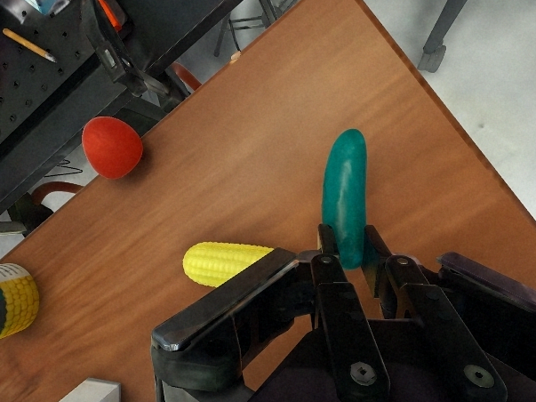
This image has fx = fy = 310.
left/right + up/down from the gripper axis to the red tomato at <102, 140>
Left 16.2 cm, then up 4.6 cm
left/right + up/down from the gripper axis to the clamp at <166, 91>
Left 16.3 cm, then up 7.9 cm
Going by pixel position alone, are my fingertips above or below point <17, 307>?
Above
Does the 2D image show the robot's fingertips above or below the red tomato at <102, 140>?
Below
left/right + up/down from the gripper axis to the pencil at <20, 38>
Left 30.5 cm, then up 12.8 cm
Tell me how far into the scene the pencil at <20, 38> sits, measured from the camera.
30.8 cm
